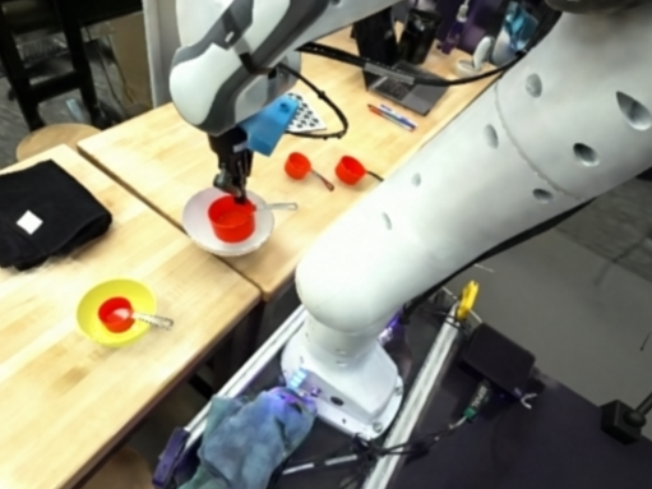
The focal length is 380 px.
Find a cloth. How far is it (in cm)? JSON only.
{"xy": [222, 469], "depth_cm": 51.6}
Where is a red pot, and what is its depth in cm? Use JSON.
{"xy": [225, 227], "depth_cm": 69.6}
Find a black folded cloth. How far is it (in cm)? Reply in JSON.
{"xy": [42, 216], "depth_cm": 69.6}
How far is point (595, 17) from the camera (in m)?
0.207
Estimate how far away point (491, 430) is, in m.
0.698
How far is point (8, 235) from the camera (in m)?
0.682
